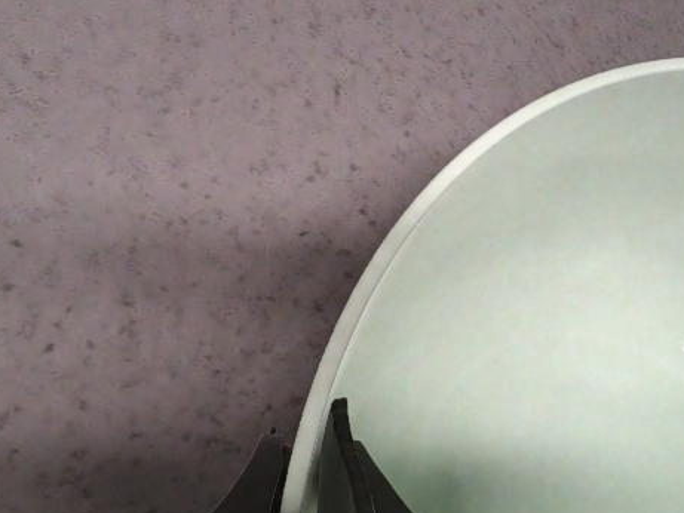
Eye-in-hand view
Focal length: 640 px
How far off is the point at [600, 18] from whoever took this picture (cm)? Answer in a sentence. Seen from the camera, the point at [600, 18] lies at a depth of 26.6 centimetres.
Determine the distance from the point at [566, 304] to the point at [528, 449]. I need it in cm. Answer in a sentence. From the point at [566, 304] to the point at [528, 449] it is 4.3 centimetres.
At what distance from the camera does the point at [528, 449] appear (cm)? Answer in a sentence. The image puts the point at [528, 449] at a depth of 18.4 centimetres.
Where along the depth axis is the point at [592, 408], counting from the camera (cm)? Answer in a sentence. The distance from the camera to the point at [592, 408] is 19.0 centimetres.
From the viewpoint of this shot, is the point at [566, 304] under 10 centimetres away? nope
